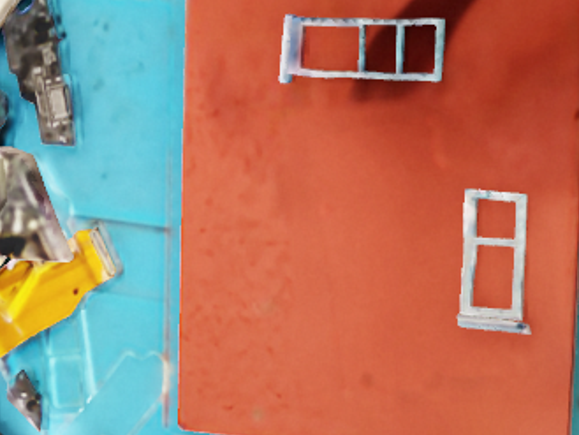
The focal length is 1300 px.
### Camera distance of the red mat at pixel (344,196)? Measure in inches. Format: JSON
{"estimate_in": 12.6}

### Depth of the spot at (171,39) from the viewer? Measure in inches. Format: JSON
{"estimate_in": 13.5}

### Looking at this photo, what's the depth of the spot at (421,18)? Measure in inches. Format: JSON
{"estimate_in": 12.2}

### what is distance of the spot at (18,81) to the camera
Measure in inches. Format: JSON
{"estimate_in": 14.1}

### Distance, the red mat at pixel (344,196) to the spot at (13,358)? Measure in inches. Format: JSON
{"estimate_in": 4.4}

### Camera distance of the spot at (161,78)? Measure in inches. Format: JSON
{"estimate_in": 13.6}

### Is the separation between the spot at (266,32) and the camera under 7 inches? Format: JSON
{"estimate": false}

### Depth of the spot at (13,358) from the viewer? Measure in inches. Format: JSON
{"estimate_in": 14.5}

